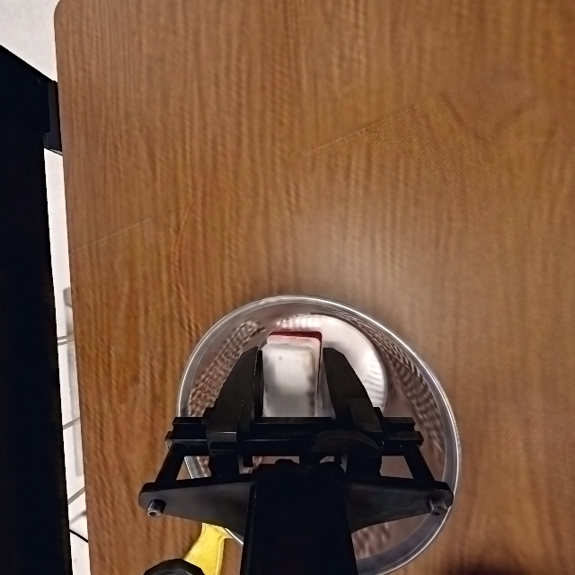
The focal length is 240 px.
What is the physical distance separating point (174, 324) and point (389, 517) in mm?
153

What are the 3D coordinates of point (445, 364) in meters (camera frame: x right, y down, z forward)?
(0.086, 0.042, 0.133)

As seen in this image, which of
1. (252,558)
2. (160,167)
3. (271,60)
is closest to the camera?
(252,558)

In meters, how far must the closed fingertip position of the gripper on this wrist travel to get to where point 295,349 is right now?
0.01

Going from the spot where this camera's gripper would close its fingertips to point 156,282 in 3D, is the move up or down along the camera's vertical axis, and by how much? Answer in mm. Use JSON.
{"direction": "up", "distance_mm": 47}

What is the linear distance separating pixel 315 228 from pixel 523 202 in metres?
0.10

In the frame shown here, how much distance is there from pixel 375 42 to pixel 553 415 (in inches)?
8.63

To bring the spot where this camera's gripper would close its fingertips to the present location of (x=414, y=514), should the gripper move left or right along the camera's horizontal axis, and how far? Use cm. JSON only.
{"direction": "right", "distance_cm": 4.0}

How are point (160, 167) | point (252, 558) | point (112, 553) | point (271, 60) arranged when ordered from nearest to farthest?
point (252, 558) < point (271, 60) < point (160, 167) < point (112, 553)

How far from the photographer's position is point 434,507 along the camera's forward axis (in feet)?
0.25

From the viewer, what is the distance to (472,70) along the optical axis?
12.6cm

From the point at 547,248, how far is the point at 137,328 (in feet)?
0.83

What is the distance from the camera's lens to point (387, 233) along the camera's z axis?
0.450ft

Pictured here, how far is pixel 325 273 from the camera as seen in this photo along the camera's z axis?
0.15 m

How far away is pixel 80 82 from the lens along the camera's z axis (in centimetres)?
18.4

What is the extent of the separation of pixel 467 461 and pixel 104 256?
0.27 metres

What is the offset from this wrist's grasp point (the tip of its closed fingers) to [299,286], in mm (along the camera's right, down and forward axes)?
(5, -44, 11)

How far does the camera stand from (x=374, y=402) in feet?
0.46

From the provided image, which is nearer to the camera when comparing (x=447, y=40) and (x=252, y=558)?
(x=252, y=558)

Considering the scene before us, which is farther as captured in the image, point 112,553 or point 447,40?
point 112,553

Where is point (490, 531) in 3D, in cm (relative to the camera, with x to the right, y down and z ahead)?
(10.9, 13.1, 13.0)

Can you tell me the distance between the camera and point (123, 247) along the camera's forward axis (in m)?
0.18

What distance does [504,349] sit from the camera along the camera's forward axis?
0.413 ft

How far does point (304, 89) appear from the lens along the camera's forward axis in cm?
14.6

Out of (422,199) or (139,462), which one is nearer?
(422,199)

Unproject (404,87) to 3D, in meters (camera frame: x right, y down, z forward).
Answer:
(0.064, -0.110, 0.133)

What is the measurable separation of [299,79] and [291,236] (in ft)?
0.31
